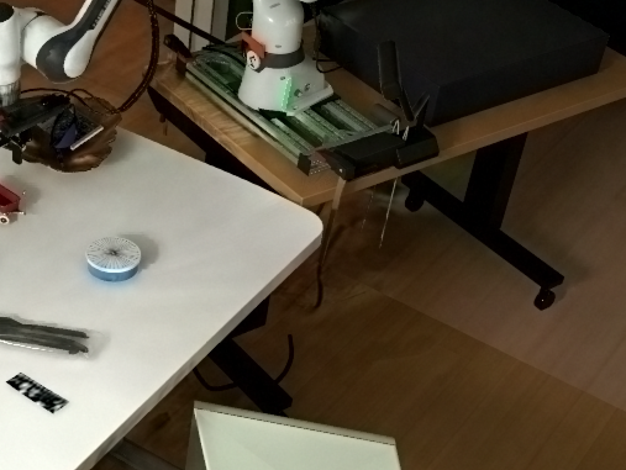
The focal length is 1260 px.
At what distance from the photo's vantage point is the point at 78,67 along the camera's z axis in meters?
2.250

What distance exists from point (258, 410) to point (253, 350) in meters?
0.225

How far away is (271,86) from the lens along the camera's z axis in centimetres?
278.3

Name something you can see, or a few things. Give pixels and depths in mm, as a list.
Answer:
- round container [117, 252]: 2354 mm

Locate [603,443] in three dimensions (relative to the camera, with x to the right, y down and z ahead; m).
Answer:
(0.729, 0.525, 3.256)

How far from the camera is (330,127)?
110.07 inches

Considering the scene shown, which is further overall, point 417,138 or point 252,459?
point 417,138

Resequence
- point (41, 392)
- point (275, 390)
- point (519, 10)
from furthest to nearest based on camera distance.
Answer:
point (519, 10)
point (275, 390)
point (41, 392)

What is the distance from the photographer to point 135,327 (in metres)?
2.237

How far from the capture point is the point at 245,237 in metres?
2.506

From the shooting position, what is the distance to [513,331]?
11.742ft

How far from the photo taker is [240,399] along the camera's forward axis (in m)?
3.198

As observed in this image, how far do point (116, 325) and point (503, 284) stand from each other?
1768mm

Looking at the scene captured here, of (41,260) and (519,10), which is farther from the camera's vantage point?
(519,10)

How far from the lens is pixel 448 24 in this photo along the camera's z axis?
10.289 ft

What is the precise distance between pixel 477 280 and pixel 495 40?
89.2cm

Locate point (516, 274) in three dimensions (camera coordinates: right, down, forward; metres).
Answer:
(0.602, 0.117, 3.804)

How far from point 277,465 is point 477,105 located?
1.148 m
